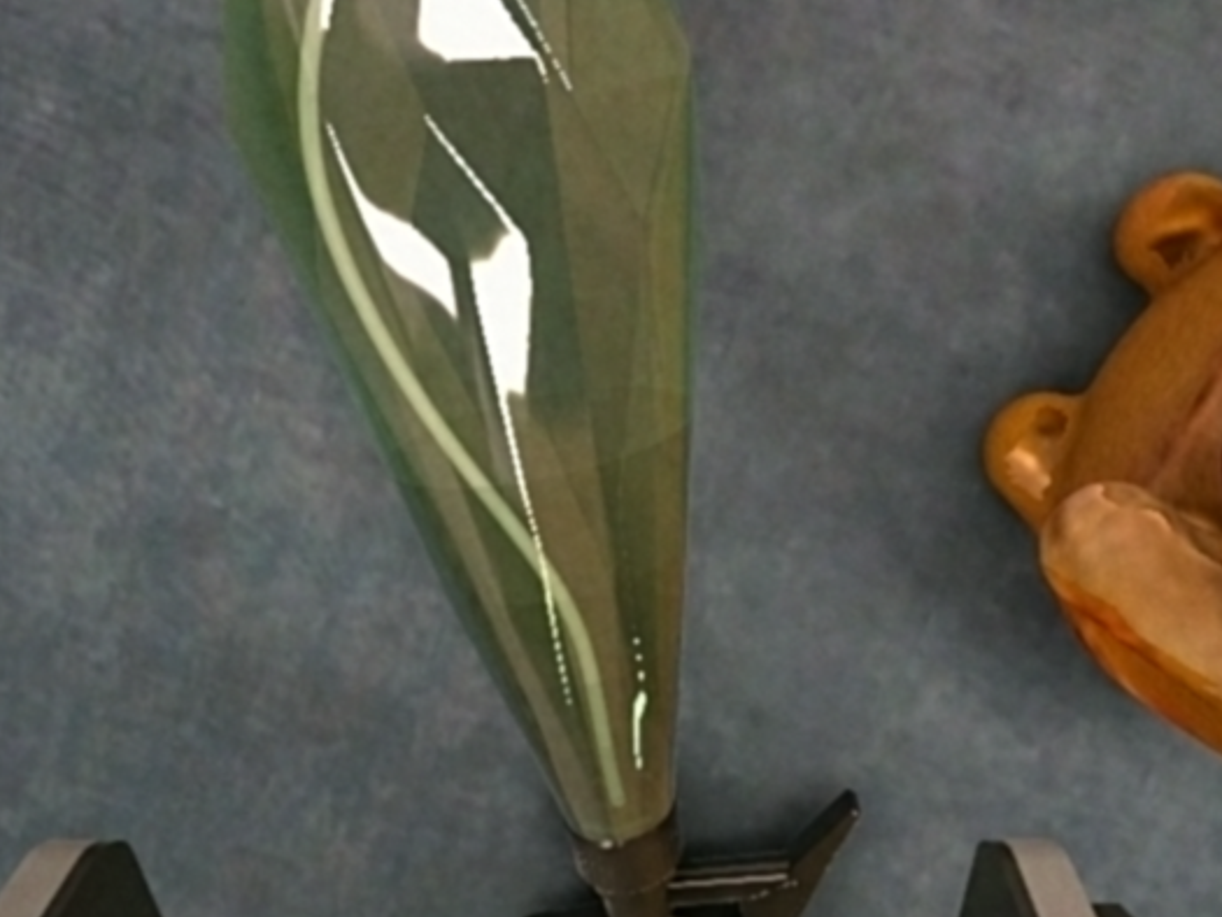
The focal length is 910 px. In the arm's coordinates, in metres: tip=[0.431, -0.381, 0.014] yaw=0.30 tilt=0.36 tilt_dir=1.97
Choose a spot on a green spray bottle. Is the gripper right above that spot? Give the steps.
Green spray bottle: at (457, 161)
Spot straight below the gripper: (627, 579)
Offset right in the picture ~ -0.026 m
Offset up in the picture ~ 0.084 m
Picture right, in the arm's axes = (cos(yaw), sin(yaw)) = (cos(0.30), sin(0.30)) = (0.955, 0.296)
Picture up, in the arm's axes = (-sin(yaw), cos(yaw)) = (-0.296, 0.955)
Move = offset right * picture right + offset up * picture up = -0.026 * (0.955, 0.296) + 0.084 * (-0.296, 0.955) = (-0.050, 0.073) m
New position = tip + move = (0.431, -0.381) + (-0.050, 0.073) = (0.381, -0.308) m
Length of the move = sqrt((-0.050)**2 + 0.073**2) = 0.088 m
Lined up (within 0.02 m)? 0.088 >= 0.02, so no
